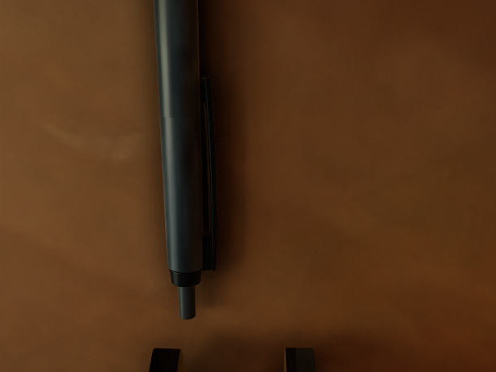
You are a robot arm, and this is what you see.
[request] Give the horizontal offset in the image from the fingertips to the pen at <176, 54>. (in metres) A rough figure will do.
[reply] 0.01 m to the left, more or less.
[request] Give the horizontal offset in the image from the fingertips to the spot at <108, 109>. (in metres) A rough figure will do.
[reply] 0.03 m to the left, more or less.
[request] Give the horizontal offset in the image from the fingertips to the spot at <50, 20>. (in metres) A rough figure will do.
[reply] 0.04 m to the left, more or less.
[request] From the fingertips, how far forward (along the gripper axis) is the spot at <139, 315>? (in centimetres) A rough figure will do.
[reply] It's 1 cm.
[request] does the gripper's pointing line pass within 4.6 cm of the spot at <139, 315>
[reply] yes
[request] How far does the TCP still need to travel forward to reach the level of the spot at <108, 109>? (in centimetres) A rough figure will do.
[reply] It's 3 cm.
